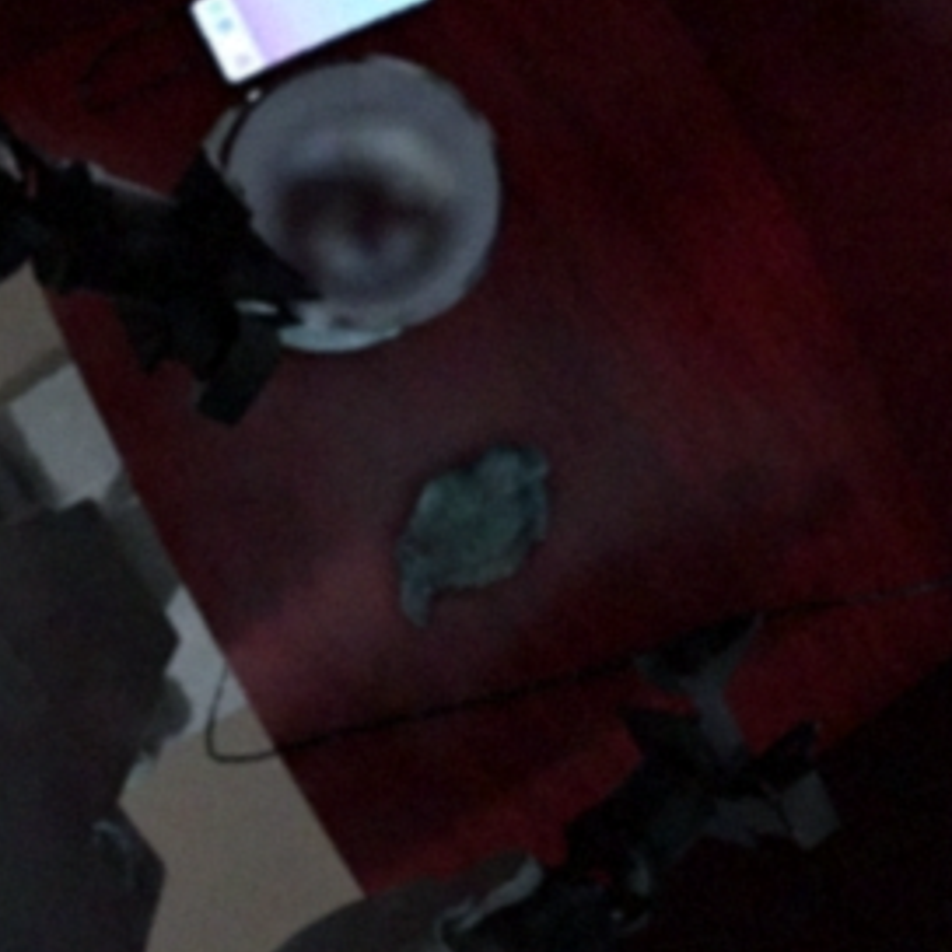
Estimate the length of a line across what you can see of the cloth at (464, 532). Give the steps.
Real size ≈ 11.8 cm
Endpoints: (399, 573), (541, 485)
Size in the image = √((541 - 399)² + (573 - 485)²) = 167 px
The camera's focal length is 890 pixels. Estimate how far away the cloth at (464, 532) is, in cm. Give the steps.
Distance = focal length · real size / size in the image = 890 · 11.8 / 167 = 62.9 cm
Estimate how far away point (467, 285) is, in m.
0.511
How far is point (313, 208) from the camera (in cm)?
54.8
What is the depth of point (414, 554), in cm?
59.0
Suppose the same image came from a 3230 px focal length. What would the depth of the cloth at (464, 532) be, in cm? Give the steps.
Distance = focal length · real size / size in the image = 3230 · 11.8 / 167 = 228.2 cm
